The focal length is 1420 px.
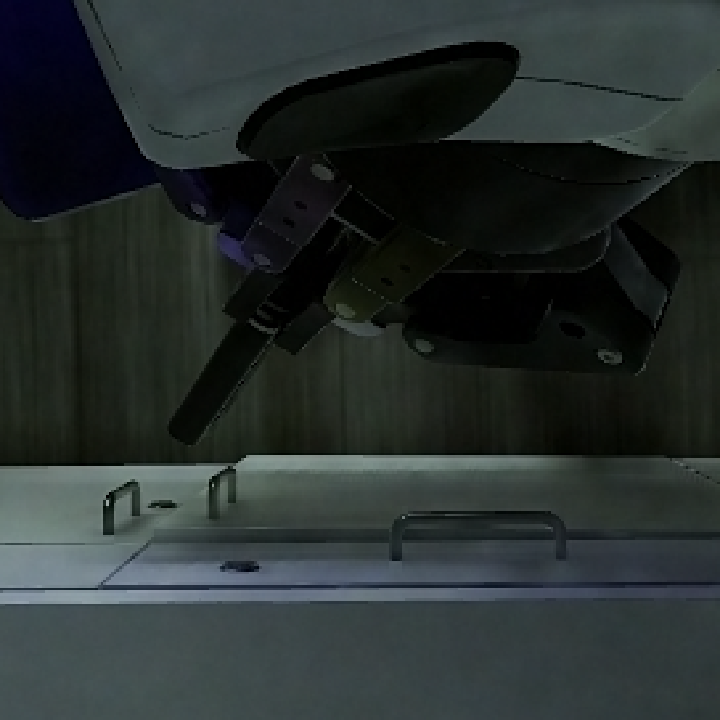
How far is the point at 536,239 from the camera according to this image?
235 mm

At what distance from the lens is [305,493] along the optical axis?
119.0 cm

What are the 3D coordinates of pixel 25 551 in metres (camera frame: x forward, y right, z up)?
(0.960, -0.228, -0.130)

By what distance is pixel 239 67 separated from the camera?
0.484 ft

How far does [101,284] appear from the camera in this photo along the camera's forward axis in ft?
5.383

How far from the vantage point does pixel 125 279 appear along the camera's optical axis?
1640 mm

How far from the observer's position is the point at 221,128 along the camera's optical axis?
0.156 metres

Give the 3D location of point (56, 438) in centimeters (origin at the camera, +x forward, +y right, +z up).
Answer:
(164.6, -35.5, -9.1)

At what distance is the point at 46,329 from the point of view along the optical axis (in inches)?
64.73

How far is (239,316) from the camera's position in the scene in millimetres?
359

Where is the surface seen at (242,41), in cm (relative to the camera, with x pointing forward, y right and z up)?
(14.8, -1.3, 3.4)

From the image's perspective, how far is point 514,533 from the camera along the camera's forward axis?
3.214 feet
